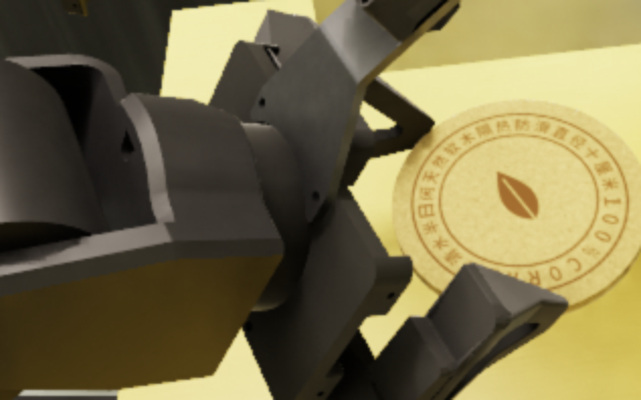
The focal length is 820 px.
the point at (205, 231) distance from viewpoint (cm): 19.6
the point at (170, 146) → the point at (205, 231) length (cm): 2.4
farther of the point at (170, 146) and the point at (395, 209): point at (395, 209)
